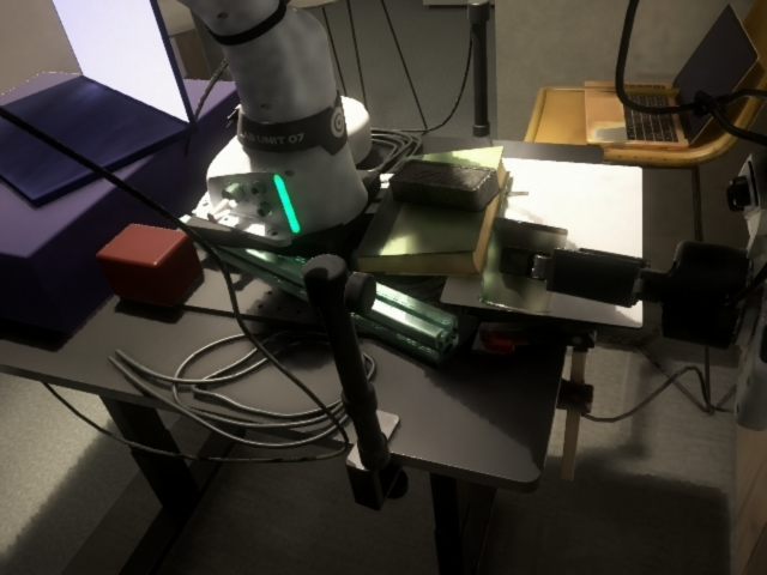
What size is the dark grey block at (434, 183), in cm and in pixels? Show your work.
True size ≈ 13.4 cm
Opposite edges: (388, 179), (499, 191)
Size in the image = sqrt((499 - 388)^2 + (191 - 179)^2) = 112 px
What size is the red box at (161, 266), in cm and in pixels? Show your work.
True size ≈ 12.6 cm
Opposite edges: (96, 255), (202, 273)
Size in the image = sqrt((202 - 96)^2 + (273 - 255)^2) = 108 px
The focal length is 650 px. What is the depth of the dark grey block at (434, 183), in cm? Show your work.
Distance from the camera = focal length * true size / size in the image = 650 * 13.4 / 112 = 77.8 cm
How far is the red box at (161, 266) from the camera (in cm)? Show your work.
Distance from the camera = focal length * true size / size in the image = 650 * 12.6 / 108 = 75.8 cm
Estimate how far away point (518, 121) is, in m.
1.914
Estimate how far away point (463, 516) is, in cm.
122.6
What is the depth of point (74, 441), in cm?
194.6
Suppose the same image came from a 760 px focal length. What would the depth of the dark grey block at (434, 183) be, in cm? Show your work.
Distance from the camera = focal length * true size / size in the image = 760 * 13.4 / 112 = 90.9 cm
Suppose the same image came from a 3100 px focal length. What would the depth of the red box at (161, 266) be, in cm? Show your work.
Distance from the camera = focal length * true size / size in the image = 3100 * 12.6 / 108 = 361.7 cm
